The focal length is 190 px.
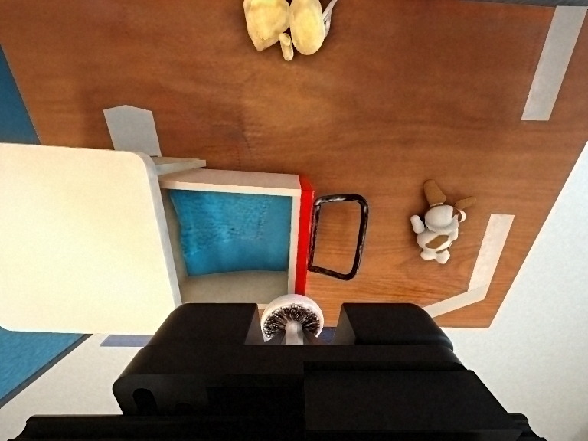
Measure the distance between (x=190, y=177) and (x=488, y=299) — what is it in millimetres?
434

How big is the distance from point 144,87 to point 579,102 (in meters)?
0.447

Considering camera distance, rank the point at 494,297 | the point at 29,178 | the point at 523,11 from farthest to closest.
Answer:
the point at 494,297 > the point at 523,11 > the point at 29,178

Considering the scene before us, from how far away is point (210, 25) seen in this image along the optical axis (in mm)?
174

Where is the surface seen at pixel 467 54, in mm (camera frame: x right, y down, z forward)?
(167, -159, 184)

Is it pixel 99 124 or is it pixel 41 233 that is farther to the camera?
pixel 99 124

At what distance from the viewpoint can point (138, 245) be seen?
0.445 feet

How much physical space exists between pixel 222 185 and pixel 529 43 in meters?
0.313

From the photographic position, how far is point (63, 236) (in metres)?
0.133

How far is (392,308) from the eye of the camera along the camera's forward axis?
1.75 inches

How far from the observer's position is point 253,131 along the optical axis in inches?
8.05

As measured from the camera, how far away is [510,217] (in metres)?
0.243

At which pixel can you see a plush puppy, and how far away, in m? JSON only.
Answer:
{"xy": [438, 230], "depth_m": 0.218}

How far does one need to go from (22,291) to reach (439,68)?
1.340 ft

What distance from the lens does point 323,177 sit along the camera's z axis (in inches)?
8.76

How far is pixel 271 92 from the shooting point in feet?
0.631

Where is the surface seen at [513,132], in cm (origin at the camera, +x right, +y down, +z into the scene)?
(24.0, -9.6, 20.9)

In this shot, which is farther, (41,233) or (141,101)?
(141,101)
